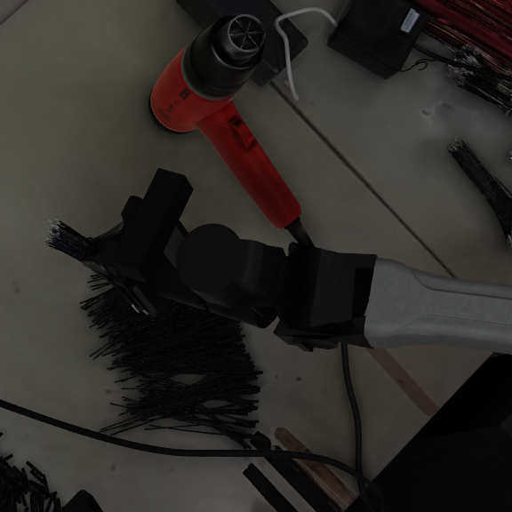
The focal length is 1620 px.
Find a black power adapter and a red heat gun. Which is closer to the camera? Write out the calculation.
Black power adapter: at (383, 41), depth ≈ 165.6 cm
Red heat gun: at (223, 49), depth ≈ 141.5 cm
Comparison: 141.5 < 165.6
Answer: red heat gun
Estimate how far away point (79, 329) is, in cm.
158.1
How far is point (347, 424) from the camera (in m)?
1.612
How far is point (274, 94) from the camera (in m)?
1.661
